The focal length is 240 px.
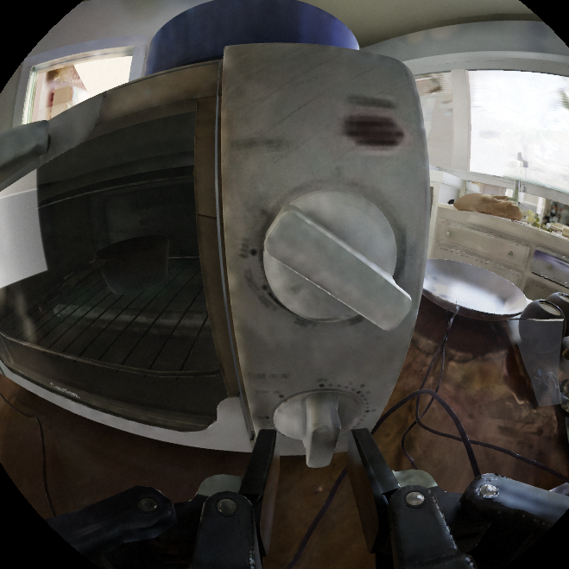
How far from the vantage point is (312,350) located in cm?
8.0

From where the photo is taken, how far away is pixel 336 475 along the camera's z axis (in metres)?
0.12

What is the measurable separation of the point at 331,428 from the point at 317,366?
0.02m

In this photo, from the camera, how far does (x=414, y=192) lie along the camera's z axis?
0.06 metres

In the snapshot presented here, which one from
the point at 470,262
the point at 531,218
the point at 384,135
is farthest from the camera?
the point at 470,262

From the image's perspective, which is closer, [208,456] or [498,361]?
[208,456]

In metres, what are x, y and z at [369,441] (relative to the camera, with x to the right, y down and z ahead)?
(0.028, 0.053, 0.067)

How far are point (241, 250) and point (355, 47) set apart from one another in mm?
97

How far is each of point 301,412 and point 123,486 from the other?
14.2 centimetres

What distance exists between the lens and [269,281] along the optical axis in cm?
6.6

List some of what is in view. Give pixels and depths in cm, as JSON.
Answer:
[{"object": "translucent grey sheet", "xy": [546, 338], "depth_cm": 12.7}, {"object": "dark metal ornament", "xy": [566, 353], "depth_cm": 10.0}, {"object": "white boxy appliance", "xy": [268, 207], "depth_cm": 6.1}, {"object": "drawer", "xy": [502, 249], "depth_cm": 97.3}]

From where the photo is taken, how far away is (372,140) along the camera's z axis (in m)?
0.05

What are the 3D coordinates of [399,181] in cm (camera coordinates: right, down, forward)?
(3.1, -2.8, 5.7)

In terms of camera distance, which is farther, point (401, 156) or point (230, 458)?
point (230, 458)

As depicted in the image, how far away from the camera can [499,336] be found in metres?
0.22

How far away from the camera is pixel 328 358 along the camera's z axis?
0.08m

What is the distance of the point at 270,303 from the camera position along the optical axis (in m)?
0.07

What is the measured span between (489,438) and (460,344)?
0.13m
